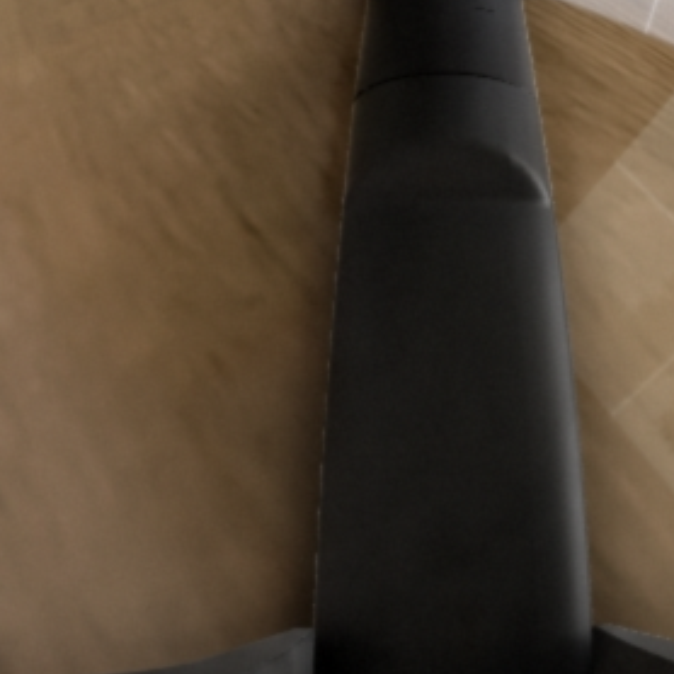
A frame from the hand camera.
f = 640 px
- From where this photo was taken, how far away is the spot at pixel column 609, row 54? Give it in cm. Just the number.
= 13.9
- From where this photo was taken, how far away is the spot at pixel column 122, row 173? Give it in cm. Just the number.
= 13.9
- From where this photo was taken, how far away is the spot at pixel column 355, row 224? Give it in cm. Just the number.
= 11.4
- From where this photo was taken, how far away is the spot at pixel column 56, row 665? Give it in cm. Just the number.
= 9.6
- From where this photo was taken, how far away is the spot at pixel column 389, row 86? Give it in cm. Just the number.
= 12.1
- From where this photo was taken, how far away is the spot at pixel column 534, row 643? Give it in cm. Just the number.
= 8.0
